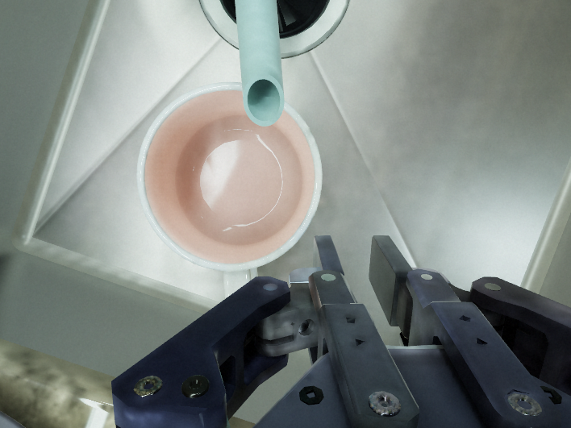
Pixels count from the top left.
the point at 183,195 camera depth	11.7 inches
shallower of the teal watering can located at 262,44 and the mug located at 225,188	the teal watering can
the point at 308,186 camera depth	9.8 inches
farther target (the point at 379,138, the point at 235,255)	the point at 379,138
